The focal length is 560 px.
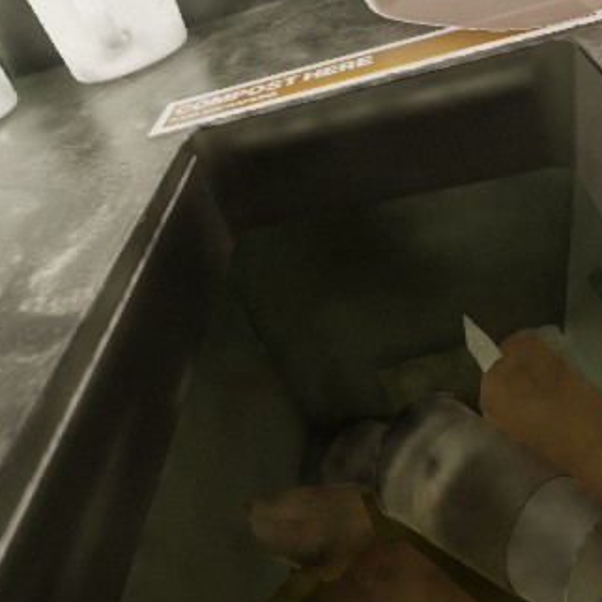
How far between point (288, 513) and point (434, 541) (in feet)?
0.31

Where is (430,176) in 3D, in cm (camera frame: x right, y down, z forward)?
(5.3, -5.1, 22.4)

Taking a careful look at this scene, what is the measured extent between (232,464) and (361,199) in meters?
0.22

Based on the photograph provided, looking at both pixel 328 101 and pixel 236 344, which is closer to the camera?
pixel 328 101

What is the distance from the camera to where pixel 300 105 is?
20.7 cm

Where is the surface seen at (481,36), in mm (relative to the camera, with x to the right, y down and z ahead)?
(68, -100, 199)

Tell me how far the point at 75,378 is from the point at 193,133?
0.12 meters

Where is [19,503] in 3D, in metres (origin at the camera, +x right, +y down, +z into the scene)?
(-0.055, 0.039, 0.117)

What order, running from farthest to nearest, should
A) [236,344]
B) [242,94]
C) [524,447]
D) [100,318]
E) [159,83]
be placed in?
1. [236,344]
2. [524,447]
3. [159,83]
4. [242,94]
5. [100,318]

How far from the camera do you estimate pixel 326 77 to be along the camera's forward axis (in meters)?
0.21

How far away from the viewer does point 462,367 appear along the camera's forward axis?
421 millimetres

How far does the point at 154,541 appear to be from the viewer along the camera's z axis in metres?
0.29

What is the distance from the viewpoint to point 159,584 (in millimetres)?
291

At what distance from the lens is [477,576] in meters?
0.34

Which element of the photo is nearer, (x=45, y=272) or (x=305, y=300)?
(x=45, y=272)

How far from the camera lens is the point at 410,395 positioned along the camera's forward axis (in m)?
0.41

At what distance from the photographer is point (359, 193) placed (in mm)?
233

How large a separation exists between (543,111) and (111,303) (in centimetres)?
16.6

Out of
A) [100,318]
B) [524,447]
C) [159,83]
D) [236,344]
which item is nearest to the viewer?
[100,318]

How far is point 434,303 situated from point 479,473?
0.463 feet

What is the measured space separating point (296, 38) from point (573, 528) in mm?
269

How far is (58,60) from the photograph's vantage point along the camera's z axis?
1.261ft

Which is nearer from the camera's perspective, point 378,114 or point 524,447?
point 378,114
